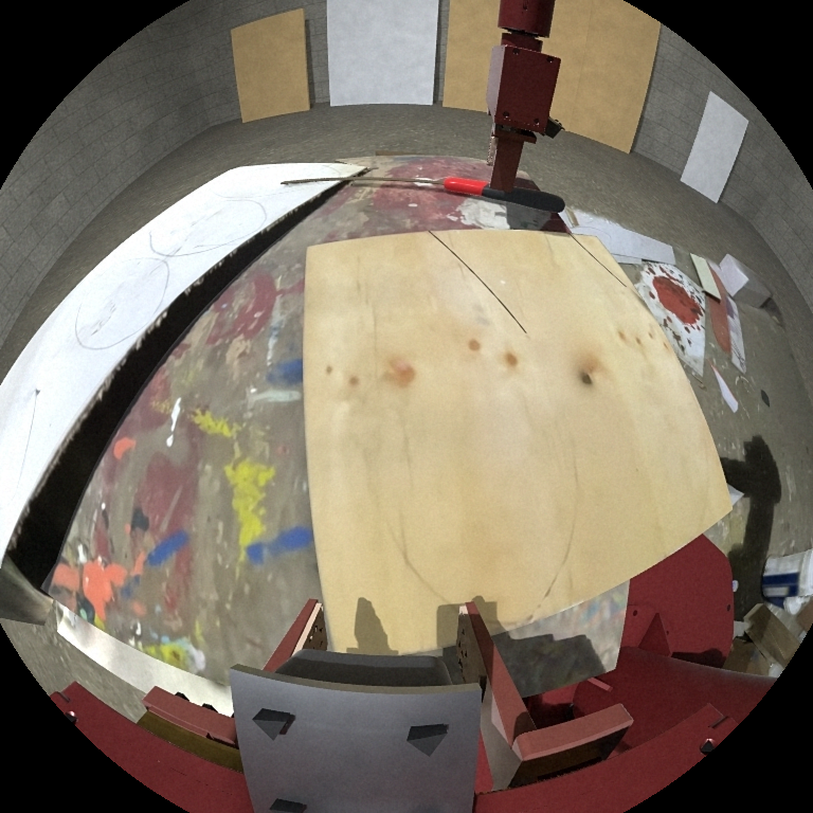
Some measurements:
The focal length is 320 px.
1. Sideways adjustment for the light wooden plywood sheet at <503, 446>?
62 millimetres to the right
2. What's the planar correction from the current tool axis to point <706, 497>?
236 millimetres to the right / 17 millimetres up
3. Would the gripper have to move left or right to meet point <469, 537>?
right
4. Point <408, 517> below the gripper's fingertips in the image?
no
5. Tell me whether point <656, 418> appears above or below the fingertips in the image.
above
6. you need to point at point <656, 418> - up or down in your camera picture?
up
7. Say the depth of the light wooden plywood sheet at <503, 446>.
approx. 179 millimetres
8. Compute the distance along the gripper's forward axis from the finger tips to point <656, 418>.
approx. 84 millimetres
